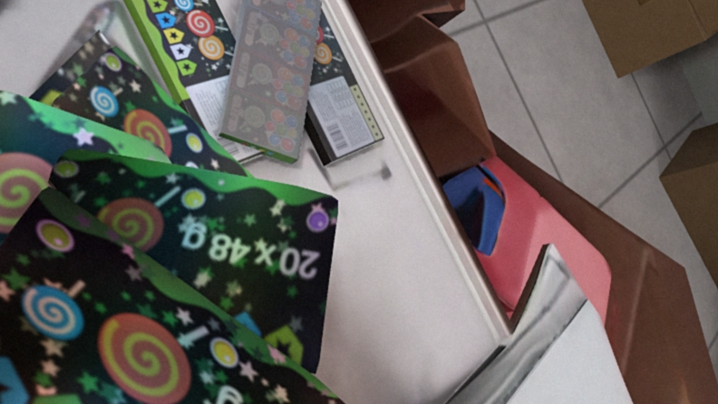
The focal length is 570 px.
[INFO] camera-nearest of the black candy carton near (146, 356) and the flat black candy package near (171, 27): the black candy carton
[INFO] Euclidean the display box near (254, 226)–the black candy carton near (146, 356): 108 mm
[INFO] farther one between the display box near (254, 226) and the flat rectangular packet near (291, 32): the flat rectangular packet
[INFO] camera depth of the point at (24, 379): 234 mm
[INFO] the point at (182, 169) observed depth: 350 mm
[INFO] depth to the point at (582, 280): 1208 mm
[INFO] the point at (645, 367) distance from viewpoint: 1297 mm
